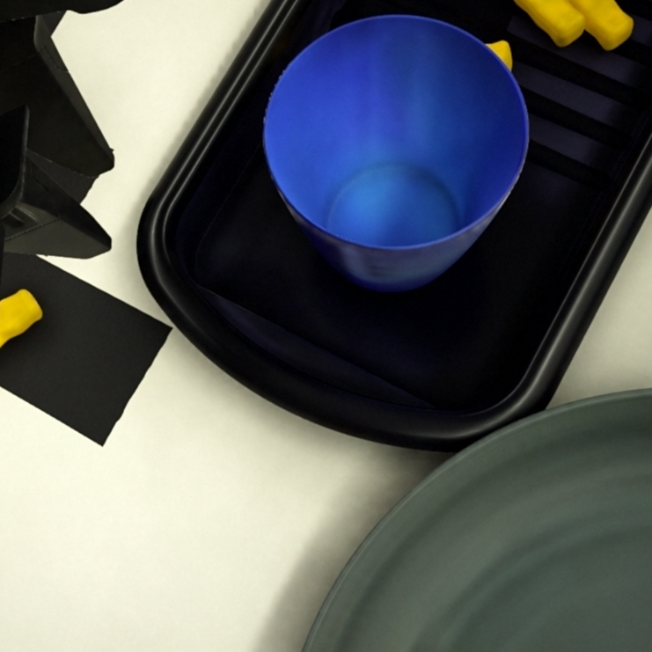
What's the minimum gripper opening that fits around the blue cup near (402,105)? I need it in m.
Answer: approx. 0.081 m
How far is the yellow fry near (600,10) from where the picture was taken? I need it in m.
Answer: approx. 0.410 m
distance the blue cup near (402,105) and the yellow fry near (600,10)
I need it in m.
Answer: approx. 0.087 m
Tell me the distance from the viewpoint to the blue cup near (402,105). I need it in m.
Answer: approx. 0.388 m
